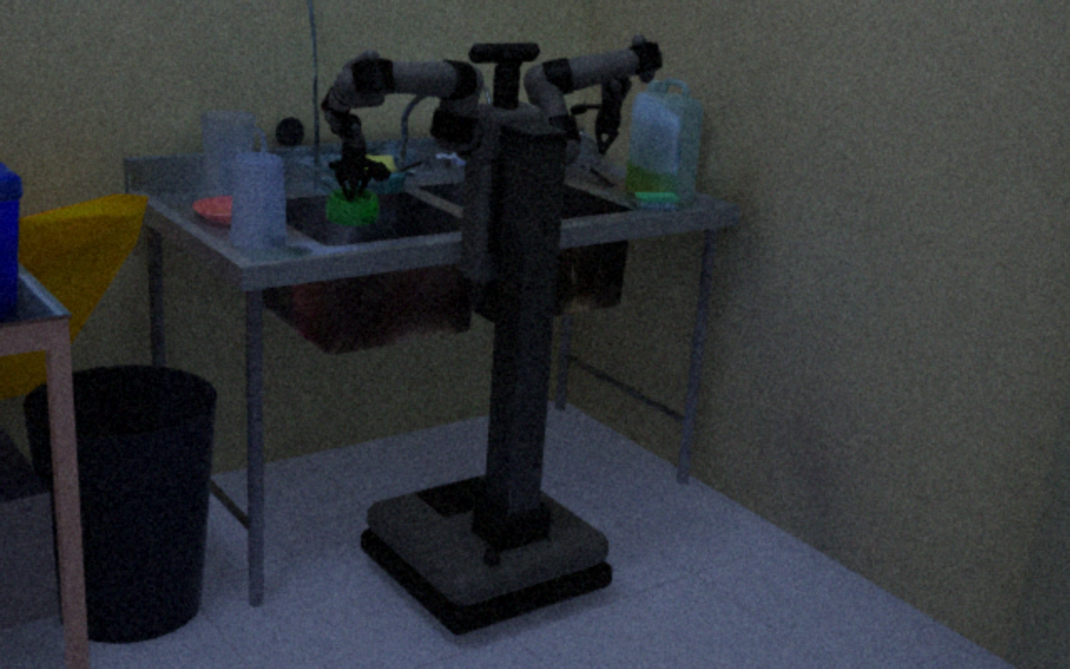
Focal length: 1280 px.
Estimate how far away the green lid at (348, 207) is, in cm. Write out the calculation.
True size ≈ 12.6 cm
Edges: (326, 207), (379, 207)
Size in pixels = 379 − 326 = 53 px
Depth = focal length × true size / size in pixels = 1280 × 12.6 / 53 = 304.3 cm
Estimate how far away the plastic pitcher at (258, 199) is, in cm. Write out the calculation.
True size ≈ 22.8 cm
Edges: (258, 152), (258, 249)
Size in pixels = 249 − 152 = 97 px
Depth = focal length × true size / size in pixels = 1280 × 22.8 / 97 = 300.9 cm
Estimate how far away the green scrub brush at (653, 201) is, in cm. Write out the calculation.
True size ≈ 13.6 cm
Edges: (630, 201), (678, 201)
Size in pixels = 678 − 630 = 48 px
Depth = focal length × true size / size in pixels = 1280 × 13.6 / 48 = 362.7 cm
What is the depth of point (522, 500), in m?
3.149
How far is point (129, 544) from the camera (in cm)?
288.8
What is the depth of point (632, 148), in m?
3.765
